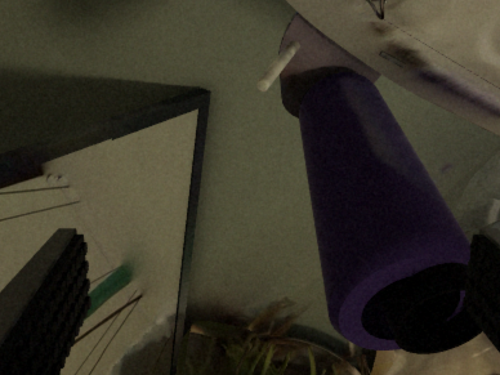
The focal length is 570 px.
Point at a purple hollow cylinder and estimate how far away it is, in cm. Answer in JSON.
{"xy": [374, 303], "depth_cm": 22.2}
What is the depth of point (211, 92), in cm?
56.0
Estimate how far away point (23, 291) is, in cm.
10.8
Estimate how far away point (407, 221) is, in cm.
18.6
